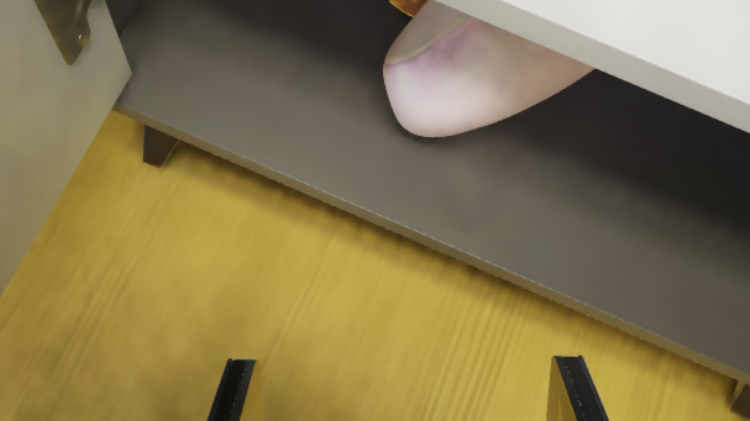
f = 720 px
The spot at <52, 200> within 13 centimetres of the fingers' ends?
nope
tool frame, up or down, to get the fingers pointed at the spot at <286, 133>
It's down in the gripper's frame.
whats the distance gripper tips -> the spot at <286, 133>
30.3 centimetres away.
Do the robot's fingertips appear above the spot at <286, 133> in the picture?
Nope.
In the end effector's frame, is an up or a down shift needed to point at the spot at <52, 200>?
You'd move down.
